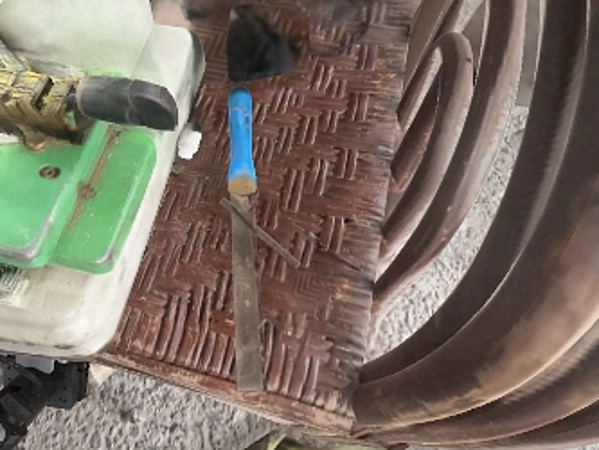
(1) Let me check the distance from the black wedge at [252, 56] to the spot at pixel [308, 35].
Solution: 7.1 centimeters
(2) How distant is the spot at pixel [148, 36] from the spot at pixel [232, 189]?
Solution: 17.1 centimeters
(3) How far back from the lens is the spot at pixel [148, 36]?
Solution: 38.5 centimeters
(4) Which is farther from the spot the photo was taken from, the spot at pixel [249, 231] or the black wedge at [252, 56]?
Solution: the black wedge at [252, 56]
